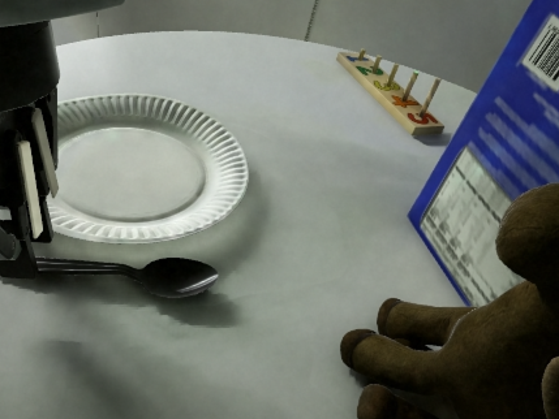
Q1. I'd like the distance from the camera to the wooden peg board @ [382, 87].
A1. About 66.7 centimeters

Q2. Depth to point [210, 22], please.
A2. About 144.1 centimeters

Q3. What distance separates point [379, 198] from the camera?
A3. About 49.0 centimeters

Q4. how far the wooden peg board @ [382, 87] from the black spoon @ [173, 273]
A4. About 44.6 centimeters

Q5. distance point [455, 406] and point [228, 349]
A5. About 14.5 centimeters

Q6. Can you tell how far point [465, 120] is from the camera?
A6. About 39.8 centimeters

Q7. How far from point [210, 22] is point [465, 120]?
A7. About 121.4 centimeters

